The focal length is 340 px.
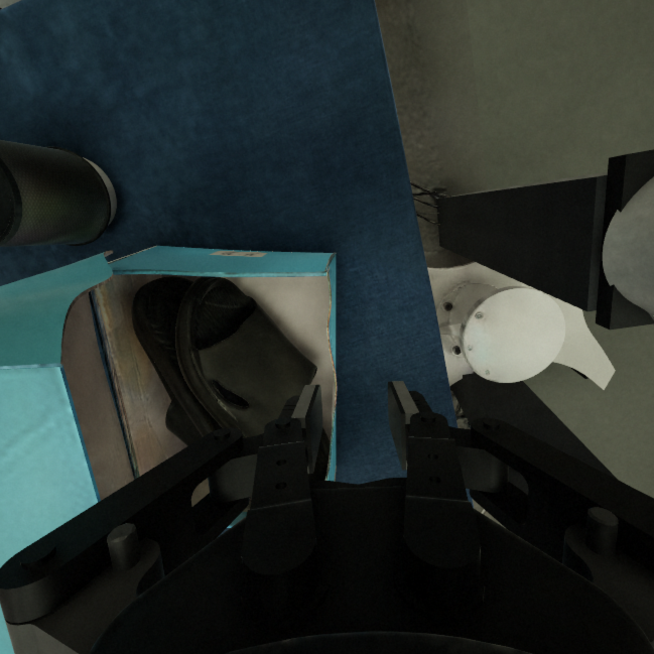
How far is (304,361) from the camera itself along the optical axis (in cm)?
35.9

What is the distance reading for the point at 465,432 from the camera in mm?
108

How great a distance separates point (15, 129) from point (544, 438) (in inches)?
36.48

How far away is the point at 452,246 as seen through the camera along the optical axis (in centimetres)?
87.6

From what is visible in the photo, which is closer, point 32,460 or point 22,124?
point 32,460

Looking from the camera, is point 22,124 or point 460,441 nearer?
point 460,441

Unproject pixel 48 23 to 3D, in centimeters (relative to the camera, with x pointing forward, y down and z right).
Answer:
(31.9, -27.0, -24.6)

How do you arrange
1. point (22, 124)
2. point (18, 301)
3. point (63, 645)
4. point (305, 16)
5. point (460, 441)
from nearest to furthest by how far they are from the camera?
1. point (63, 645)
2. point (460, 441)
3. point (18, 301)
4. point (305, 16)
5. point (22, 124)

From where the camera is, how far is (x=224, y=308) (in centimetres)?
34.7

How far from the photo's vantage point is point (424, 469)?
7.5 centimetres

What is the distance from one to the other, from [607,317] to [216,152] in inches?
17.27

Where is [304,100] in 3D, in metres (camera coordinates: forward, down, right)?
(0.317, -0.212, -0.019)

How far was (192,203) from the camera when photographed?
1.174ft

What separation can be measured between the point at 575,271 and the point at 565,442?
455 millimetres

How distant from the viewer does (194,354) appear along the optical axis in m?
0.298

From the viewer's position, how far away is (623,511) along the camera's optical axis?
0.209ft

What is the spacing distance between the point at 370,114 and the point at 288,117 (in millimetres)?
77

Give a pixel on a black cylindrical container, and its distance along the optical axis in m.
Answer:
(31, 209), 0.271 m
